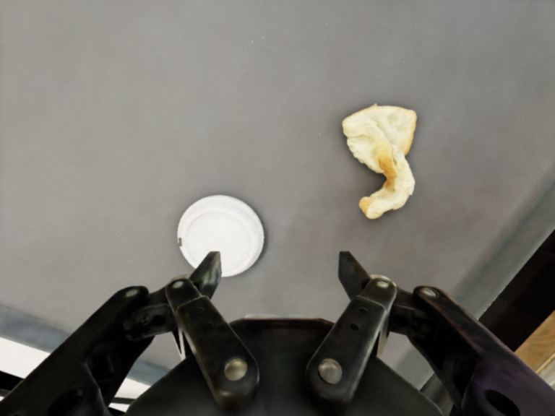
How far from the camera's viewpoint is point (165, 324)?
0.297 feet

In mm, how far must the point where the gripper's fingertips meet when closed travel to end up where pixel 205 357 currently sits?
102

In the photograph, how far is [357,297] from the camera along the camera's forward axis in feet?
0.260

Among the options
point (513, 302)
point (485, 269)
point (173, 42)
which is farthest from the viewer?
point (513, 302)

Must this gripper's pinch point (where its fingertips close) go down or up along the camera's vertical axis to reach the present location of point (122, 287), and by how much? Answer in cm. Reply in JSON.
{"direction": "down", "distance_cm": 5.7}

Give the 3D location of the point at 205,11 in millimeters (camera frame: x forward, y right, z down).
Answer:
(173, -64, -175)

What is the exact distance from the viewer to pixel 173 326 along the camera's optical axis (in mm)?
92

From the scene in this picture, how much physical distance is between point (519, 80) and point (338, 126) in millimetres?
179

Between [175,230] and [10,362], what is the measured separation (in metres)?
0.300

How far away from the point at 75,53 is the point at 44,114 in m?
0.067

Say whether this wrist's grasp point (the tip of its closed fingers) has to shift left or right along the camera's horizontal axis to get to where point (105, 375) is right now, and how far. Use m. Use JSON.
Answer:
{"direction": "left", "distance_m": 0.064}

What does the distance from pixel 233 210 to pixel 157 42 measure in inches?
6.61

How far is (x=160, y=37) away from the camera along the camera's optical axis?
176mm

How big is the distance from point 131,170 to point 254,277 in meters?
0.177

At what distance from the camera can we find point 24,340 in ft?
0.718

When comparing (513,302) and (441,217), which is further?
(513,302)

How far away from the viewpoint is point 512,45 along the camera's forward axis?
0.598 ft

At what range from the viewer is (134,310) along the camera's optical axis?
8.2 cm

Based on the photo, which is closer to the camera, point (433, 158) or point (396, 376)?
point (396, 376)

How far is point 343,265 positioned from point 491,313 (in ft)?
1.776

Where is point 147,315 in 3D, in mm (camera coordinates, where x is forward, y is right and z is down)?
(87, -58, 49)

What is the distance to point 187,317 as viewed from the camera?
0.069 meters

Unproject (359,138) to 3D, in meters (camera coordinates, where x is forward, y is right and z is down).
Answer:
(0.189, 0.080, -0.068)

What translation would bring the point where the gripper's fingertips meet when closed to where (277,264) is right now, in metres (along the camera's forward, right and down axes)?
(0.073, -0.001, 0.030)

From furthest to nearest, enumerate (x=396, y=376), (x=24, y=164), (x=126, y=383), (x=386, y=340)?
(x=126, y=383) > (x=24, y=164) > (x=386, y=340) > (x=396, y=376)

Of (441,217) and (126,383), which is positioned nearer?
(441,217)

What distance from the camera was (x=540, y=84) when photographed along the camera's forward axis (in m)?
0.190
